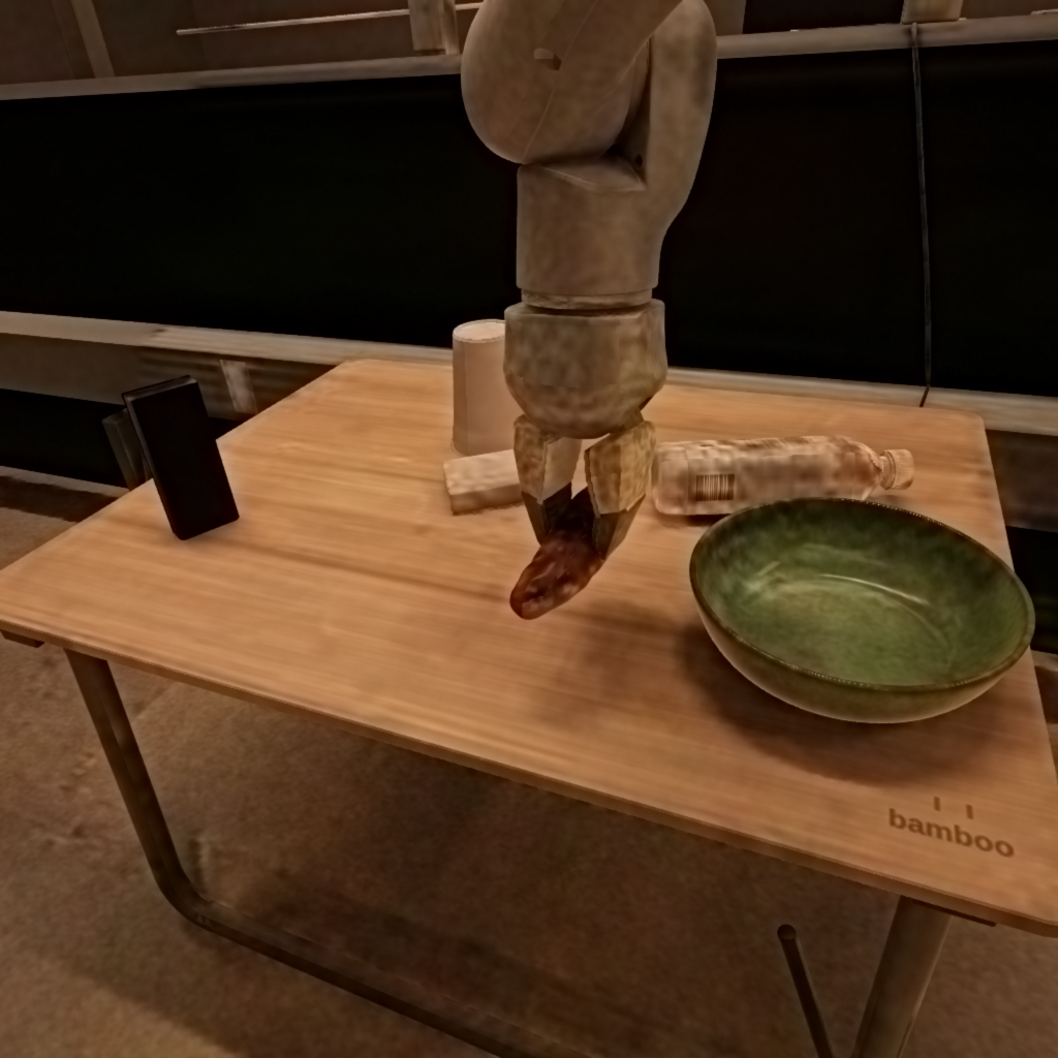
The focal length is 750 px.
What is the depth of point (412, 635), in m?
0.551
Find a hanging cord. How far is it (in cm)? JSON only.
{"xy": [928, 371], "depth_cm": 92.8}
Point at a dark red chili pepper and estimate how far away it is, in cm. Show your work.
Pixel: (564, 563)
Edge pixels: (542, 543), (591, 578)
Apparent size = √((591 - 542)² + (578 - 543)²) = 60 px
True size ≈ 3.8 cm
Distance from the camera = focal length · true size / apparent size = 750 · 3.8 / 60 = 47.5 cm
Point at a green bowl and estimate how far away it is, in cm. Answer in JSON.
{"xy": [781, 619], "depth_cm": 52.3}
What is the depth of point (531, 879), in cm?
86.8
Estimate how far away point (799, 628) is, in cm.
51.3
